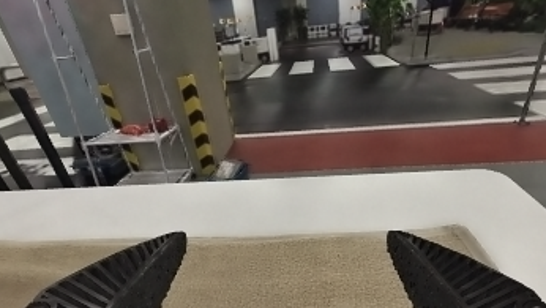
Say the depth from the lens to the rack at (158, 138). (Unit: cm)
Depth: 190.5 centimeters.
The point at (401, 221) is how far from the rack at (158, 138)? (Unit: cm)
Roughly 177.0 centimeters in a straight line.
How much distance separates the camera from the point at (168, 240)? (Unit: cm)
Approximately 11.8 centimeters.
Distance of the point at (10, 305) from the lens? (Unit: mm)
Roughly 356 millimeters.
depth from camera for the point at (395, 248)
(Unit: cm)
11.7 centimeters, roughly.
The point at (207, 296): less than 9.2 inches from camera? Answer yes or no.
No.
